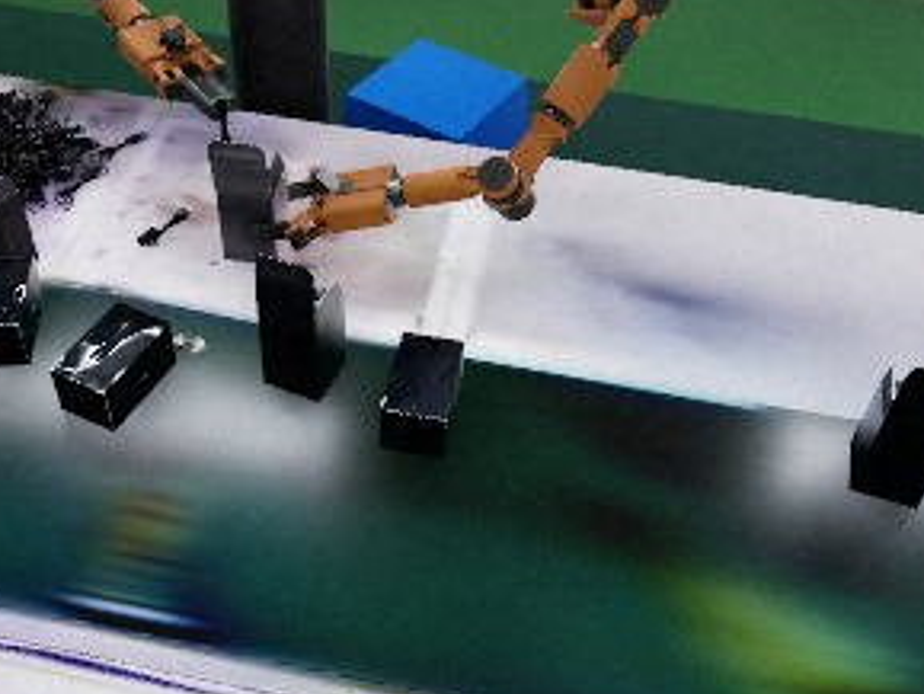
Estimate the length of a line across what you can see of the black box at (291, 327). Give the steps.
Real size ≈ 9.5 cm
Opposite edges: (259, 327), (344, 327)
Size in pixels = 344 − 259 = 85 px
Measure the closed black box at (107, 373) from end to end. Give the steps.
Real size ≈ 13.9 cm
Opposite edges: (69, 412), (161, 320)
Size in pixels = √((161 − 69)² + (412 − 320)²) = 130 px
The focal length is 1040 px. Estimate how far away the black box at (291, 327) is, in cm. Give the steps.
Depth = focal length × real size ÷ size in pixels = 1040 × 9.5 ÷ 85 = 116.2 cm
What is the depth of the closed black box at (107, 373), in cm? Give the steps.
Depth = focal length × real size ÷ size in pixels = 1040 × 13.9 ÷ 130 = 111.2 cm
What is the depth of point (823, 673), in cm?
98.4
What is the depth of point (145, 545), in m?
1.046
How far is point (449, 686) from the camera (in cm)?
95.5
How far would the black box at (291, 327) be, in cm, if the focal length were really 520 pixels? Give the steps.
Depth = focal length × real size ÷ size in pixels = 520 × 9.5 ÷ 85 = 58.1 cm
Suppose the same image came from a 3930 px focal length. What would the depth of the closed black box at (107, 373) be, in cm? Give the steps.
Depth = focal length × real size ÷ size in pixels = 3930 × 13.9 ÷ 130 = 420.2 cm
